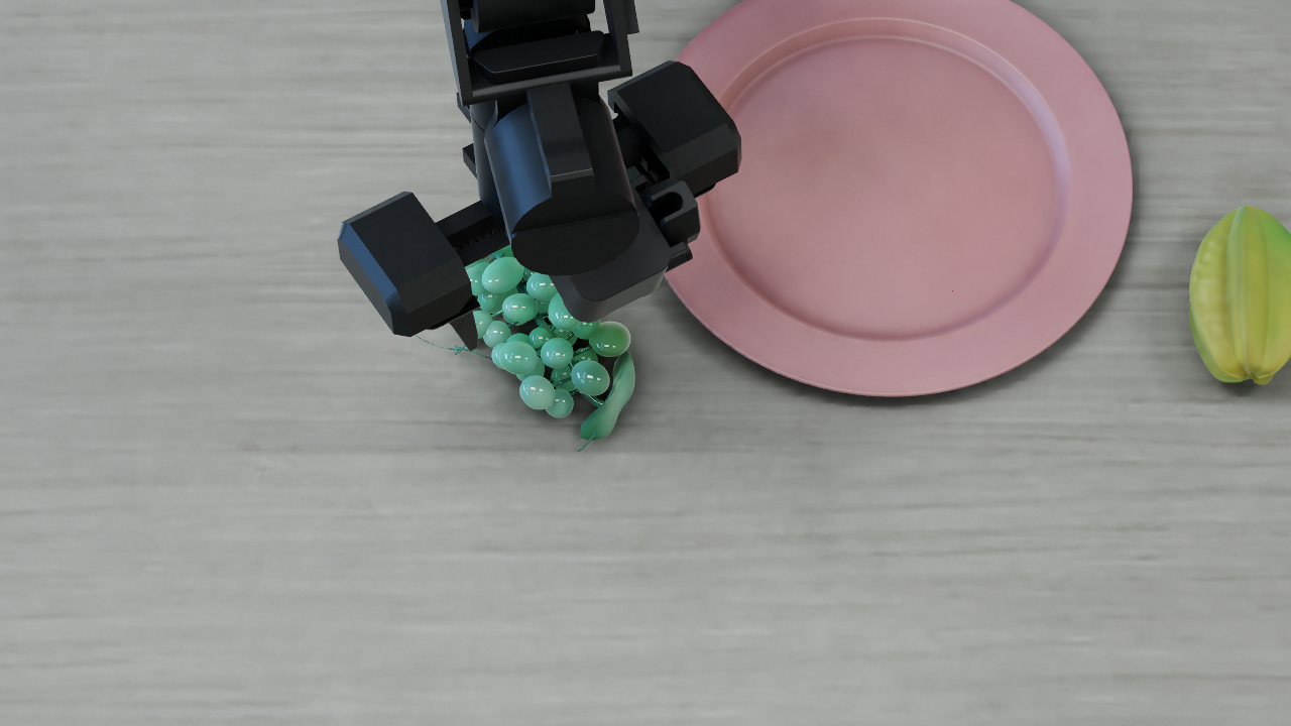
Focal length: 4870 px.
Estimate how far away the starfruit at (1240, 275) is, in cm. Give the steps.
Actual size ≈ 9.0 cm
Endpoints: (1240, 207), (1240, 382)
Size in the image = 382 − 207 = 175 px
Depth = focal length × actual size / size in the image = 4870 × 9.0 / 175 = 250.5 cm
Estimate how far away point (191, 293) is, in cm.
241.1
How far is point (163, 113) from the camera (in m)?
2.460
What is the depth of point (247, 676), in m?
2.312
